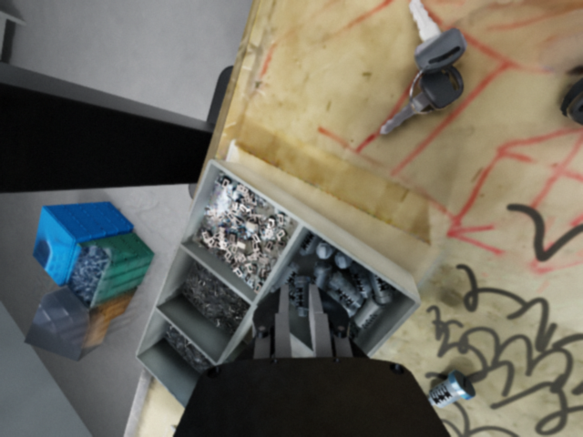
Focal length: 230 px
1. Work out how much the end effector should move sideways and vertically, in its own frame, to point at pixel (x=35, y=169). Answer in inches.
Move 15 inches left and 4 inches up.
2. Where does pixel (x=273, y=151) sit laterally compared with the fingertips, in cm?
2 centimetres left, approximately.
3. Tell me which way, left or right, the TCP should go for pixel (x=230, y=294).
Left, judging by the image.
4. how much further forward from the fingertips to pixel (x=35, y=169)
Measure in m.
I'd say 0.18 metres.
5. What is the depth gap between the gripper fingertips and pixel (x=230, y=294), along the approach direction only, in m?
Approximately 0.04 metres.
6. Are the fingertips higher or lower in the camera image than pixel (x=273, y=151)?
The fingertips are lower in the camera image.
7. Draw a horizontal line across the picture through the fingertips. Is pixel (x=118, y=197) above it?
Yes.
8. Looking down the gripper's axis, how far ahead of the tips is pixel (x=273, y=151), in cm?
Pixel (x=273, y=151): 4 centimetres.
